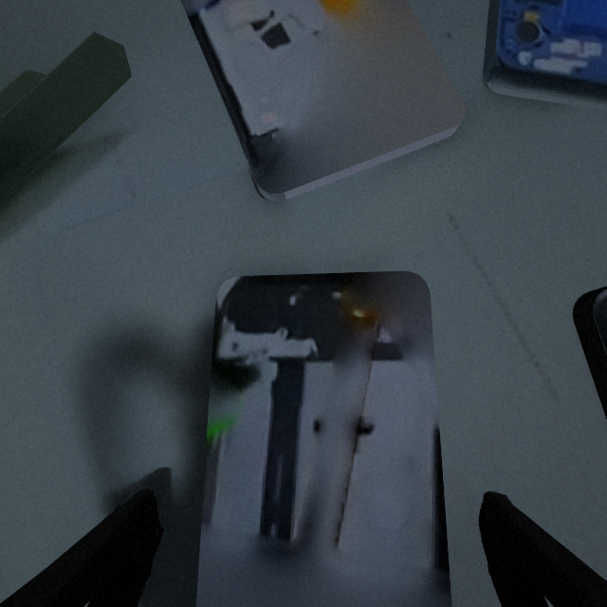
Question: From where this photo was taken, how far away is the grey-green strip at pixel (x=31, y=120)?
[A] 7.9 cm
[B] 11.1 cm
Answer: [B]

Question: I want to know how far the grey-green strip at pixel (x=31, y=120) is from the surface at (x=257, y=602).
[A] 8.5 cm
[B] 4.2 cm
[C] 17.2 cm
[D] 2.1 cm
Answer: [C]

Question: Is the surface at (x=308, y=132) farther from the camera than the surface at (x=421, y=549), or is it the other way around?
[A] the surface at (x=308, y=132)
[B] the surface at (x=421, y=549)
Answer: [A]

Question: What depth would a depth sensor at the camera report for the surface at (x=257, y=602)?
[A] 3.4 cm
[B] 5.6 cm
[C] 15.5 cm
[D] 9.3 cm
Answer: [D]

